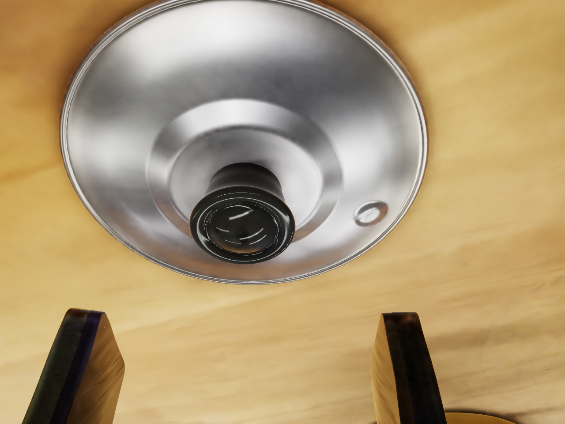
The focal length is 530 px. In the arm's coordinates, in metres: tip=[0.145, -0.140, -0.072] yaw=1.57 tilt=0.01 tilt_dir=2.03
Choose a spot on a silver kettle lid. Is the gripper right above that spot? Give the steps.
Silver kettle lid: pixel (323, 167)
Where the gripper would land: (250, 245)
Offset right in the image ≈ 0.018 m
Offset up in the image ≈ 0.009 m
Image right, in the arm's axes = (cos(yaw), sin(yaw)) = (cos(1.57), sin(1.57)) = (0.001, 1.000)
Image up, in the arm's axes = (-sin(yaw), cos(yaw)) = (-1.000, 0.001)
Move = offset right · image right + offset up · image up = 0.018 · (0.001, 1.000) + 0.009 · (-1.000, 0.001) = (-0.009, 0.018) m
Target = tip + move = (0.145, -0.140) + (-0.009, 0.018) = (0.136, -0.122) m
Length of the move = √((-0.009)² + 0.018²) = 0.02012 m
Lined up (within 0.02 m)? 0.02012 ≥ 0.02, so no
